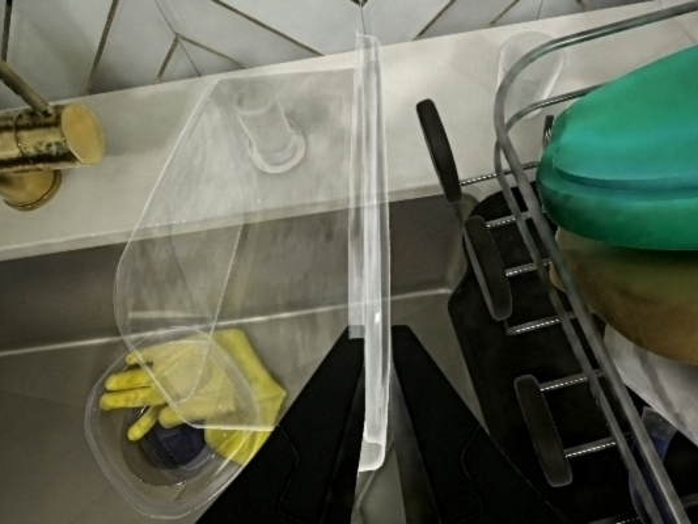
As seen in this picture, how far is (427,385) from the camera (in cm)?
7.9

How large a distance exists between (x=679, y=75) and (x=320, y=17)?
10.51 inches

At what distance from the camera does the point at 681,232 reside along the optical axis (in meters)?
0.14

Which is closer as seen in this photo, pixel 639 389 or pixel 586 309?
pixel 586 309

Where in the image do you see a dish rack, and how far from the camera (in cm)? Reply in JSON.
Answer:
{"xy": [496, 277], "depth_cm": 15.7}

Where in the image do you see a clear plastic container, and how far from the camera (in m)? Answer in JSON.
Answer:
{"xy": [299, 237], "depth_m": 0.112}

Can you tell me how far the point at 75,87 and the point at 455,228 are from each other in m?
0.36

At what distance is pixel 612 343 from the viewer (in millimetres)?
192

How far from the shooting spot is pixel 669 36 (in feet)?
1.17

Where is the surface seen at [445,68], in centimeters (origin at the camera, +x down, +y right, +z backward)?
(-16.2, 8.2, -37.6)

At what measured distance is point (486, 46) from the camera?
37.9 cm

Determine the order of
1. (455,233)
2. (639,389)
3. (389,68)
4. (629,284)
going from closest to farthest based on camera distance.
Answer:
(629,284) < (639,389) < (389,68) < (455,233)

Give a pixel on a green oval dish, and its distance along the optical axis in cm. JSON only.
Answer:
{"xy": [693, 146], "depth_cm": 14.8}

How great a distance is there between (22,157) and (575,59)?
1.378ft

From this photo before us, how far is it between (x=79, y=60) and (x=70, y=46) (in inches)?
0.57

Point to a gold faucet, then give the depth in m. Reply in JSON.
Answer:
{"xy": [0, 165], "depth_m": 0.330}

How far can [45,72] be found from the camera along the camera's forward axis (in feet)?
1.31

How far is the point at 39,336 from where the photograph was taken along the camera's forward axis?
1.864 ft

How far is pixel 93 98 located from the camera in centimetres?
42.2

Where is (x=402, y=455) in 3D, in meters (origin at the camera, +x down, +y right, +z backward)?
(0.036, 0.010, -0.084)

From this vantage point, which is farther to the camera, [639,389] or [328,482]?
[639,389]
